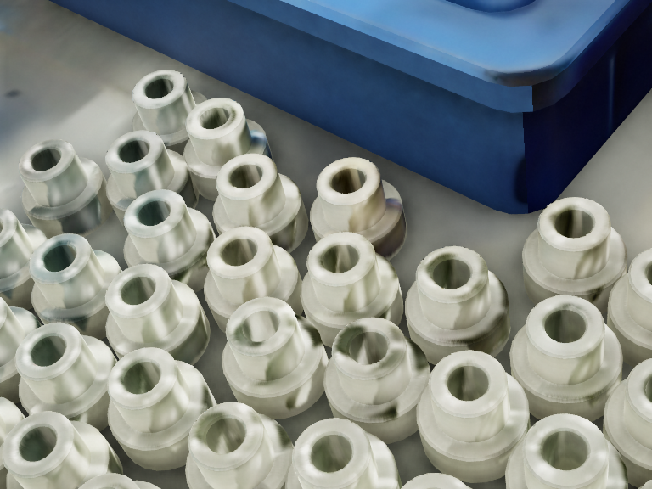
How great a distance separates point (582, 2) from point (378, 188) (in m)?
0.08

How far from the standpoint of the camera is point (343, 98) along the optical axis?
1.109 ft

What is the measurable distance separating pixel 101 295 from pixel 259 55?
0.335ft

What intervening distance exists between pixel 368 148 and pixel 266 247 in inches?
2.77

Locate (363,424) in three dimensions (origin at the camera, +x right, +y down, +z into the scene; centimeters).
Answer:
(1.0, 4.8, 27.2)

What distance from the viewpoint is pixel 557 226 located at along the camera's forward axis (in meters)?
0.29

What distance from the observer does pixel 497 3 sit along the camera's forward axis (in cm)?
27.4

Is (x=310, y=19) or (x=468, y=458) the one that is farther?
(x=310, y=19)

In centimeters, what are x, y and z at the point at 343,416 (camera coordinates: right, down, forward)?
(0.5, 4.6, 27.4)

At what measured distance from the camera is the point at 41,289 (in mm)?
310

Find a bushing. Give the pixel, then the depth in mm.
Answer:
[481, 435], 257 mm

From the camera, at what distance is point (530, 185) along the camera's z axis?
0.31 m

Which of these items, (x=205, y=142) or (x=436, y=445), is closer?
(x=436, y=445)

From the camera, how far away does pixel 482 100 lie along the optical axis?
0.27 m

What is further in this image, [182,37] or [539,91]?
[182,37]

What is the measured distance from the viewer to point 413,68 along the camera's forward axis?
0.28m

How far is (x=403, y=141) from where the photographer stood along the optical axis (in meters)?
0.33

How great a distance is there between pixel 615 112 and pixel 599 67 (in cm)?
2.9
